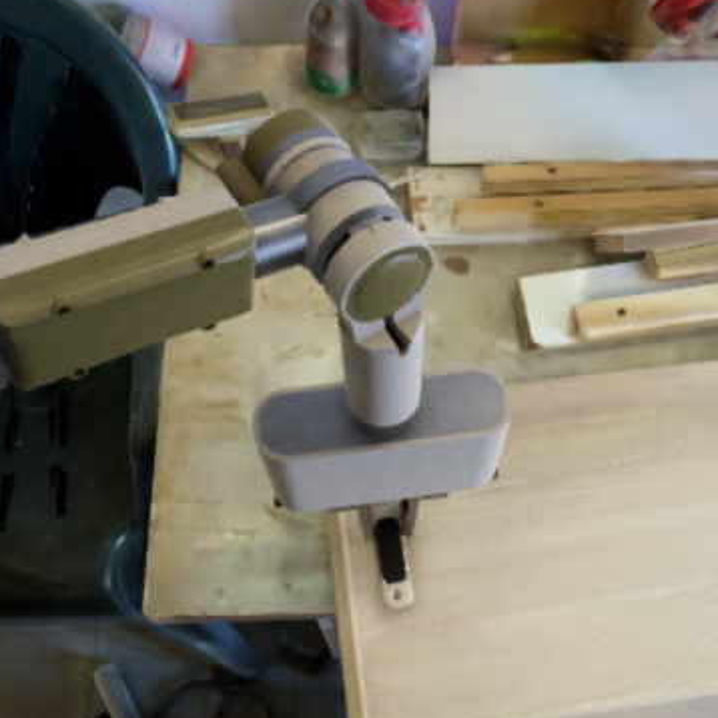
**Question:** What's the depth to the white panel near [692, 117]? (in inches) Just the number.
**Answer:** 32.9

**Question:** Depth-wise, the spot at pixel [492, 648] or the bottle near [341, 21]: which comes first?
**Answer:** spot at pixel [492, 648]

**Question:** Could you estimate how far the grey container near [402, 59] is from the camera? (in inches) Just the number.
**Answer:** 33.2

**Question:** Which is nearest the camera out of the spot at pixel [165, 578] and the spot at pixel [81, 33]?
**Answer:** spot at pixel [165, 578]

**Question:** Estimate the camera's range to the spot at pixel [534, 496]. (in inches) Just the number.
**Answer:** 27.9

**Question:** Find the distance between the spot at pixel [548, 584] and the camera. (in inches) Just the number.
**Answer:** 26.5

